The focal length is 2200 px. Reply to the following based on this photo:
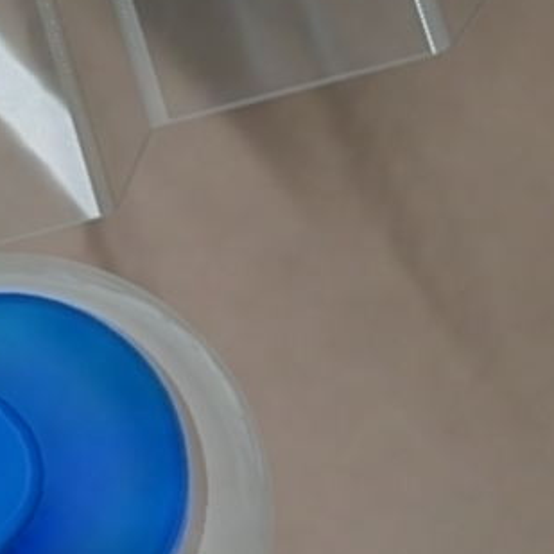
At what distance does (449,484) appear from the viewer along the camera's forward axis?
602mm

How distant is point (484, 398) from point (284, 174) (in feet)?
0.278

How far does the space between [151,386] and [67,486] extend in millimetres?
22

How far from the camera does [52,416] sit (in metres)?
0.347

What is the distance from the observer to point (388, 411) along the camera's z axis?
60.6cm

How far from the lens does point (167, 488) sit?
13.66 inches

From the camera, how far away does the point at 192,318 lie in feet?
1.997

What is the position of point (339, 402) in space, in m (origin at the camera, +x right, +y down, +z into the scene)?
(0.017, 0.035, 0.606)

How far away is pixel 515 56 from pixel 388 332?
0.092 meters

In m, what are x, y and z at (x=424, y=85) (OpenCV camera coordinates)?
(0.042, -0.055, 0.634)

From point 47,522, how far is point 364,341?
0.909 feet

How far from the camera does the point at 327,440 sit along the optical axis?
603 mm

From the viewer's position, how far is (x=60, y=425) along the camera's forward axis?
34.6cm

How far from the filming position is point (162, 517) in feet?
1.134

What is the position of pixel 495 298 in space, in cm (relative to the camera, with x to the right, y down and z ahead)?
(6.1, 0.6, 61.8)

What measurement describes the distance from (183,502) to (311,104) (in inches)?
11.59

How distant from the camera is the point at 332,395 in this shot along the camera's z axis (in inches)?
23.87

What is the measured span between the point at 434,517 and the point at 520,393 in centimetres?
4.3
